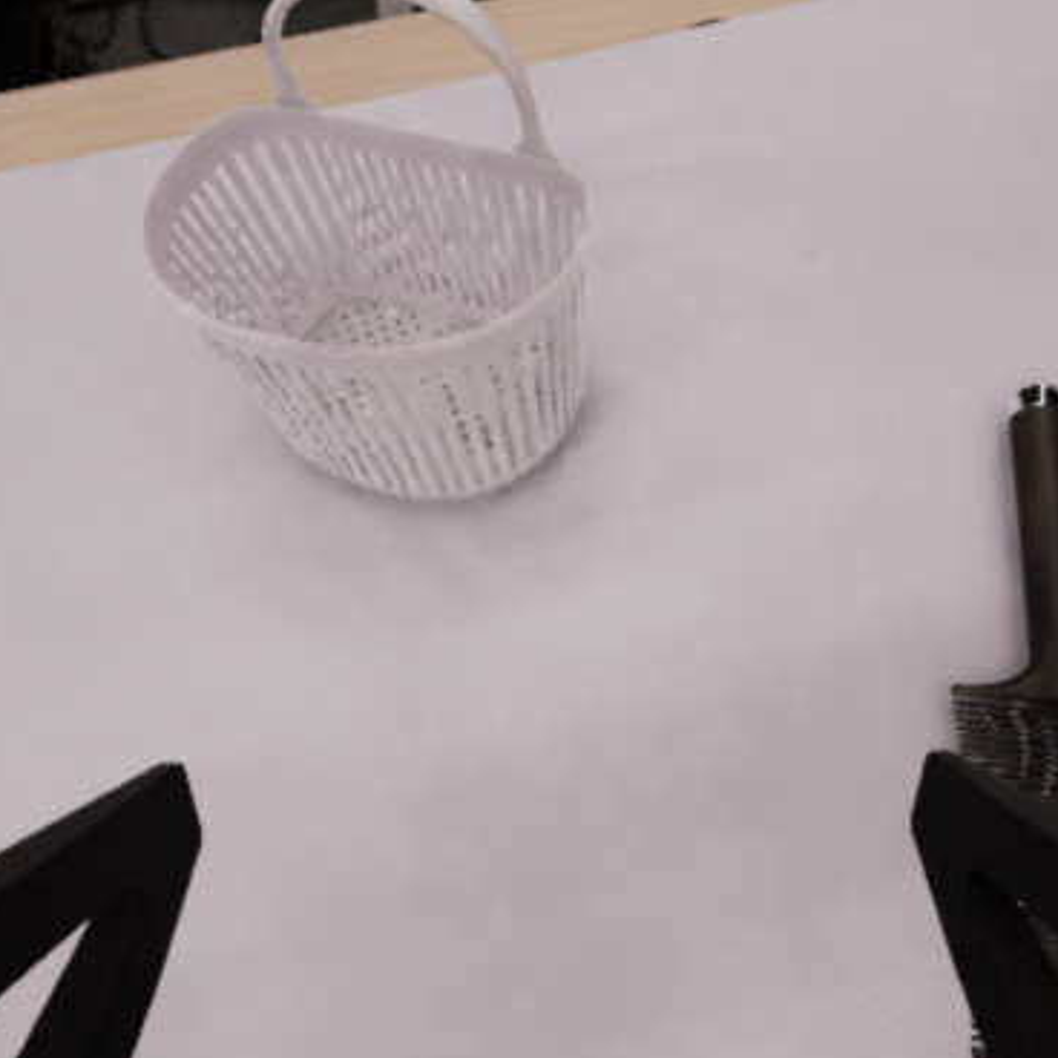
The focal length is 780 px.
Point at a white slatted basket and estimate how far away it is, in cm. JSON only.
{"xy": [303, 363], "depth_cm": 22.3}
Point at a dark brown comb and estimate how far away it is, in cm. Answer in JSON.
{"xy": [1053, 656], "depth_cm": 24.8}
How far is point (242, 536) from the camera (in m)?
0.30
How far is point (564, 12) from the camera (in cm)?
46.2
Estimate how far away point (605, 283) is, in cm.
34.2
